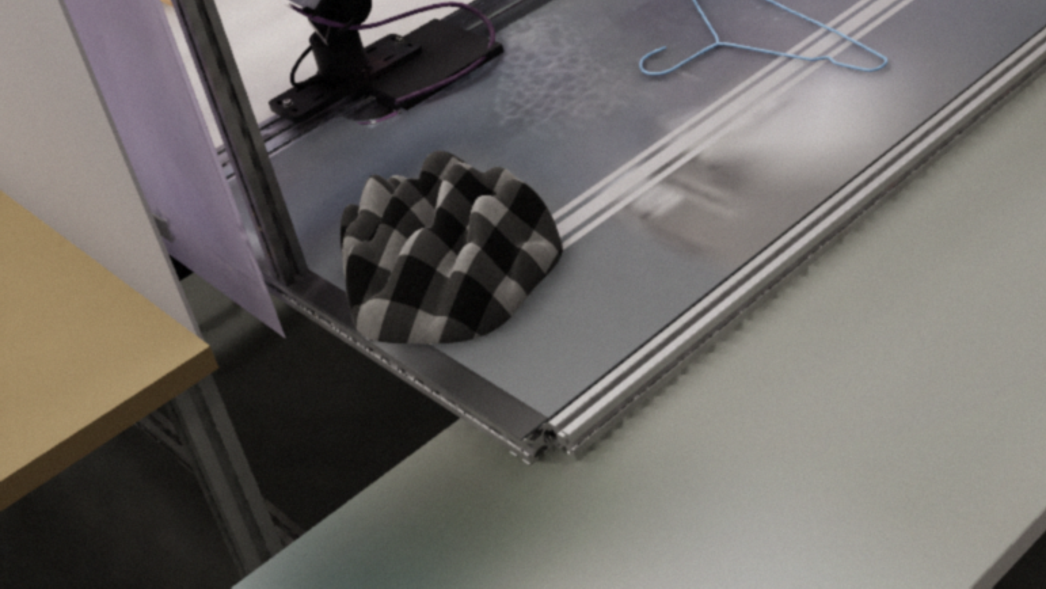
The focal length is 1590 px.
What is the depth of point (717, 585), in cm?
130.1
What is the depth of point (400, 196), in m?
1.603
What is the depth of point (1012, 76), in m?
1.832
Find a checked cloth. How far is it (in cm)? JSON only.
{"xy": [398, 239], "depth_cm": 158.4}
